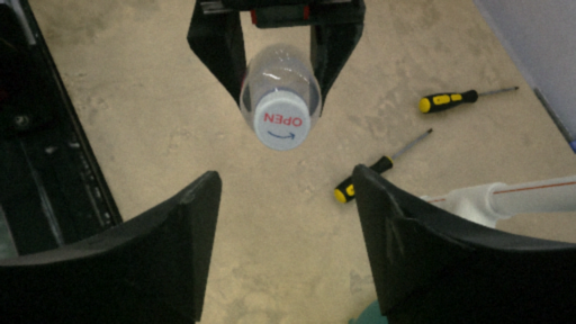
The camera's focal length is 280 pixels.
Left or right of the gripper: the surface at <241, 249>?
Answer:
left
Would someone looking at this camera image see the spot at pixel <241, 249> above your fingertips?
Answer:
no
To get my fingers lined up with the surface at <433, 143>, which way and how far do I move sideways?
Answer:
24.5 centimeters right
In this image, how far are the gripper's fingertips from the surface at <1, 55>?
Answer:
about 43.7 centimeters
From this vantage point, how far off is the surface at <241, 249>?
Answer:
about 39.1 centimeters
